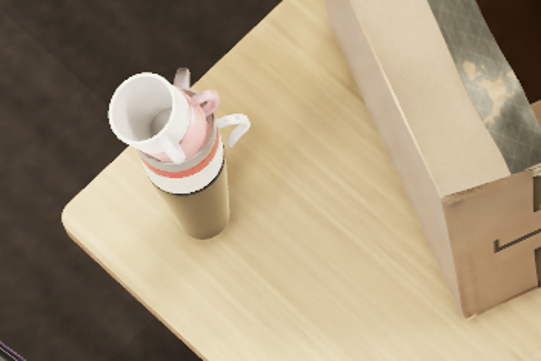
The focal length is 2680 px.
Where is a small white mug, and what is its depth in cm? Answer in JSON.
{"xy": [134, 120], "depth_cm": 230.9}
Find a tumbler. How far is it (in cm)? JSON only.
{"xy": [192, 209], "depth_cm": 240.3}
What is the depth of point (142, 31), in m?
3.500
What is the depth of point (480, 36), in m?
2.189
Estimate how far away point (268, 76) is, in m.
2.542
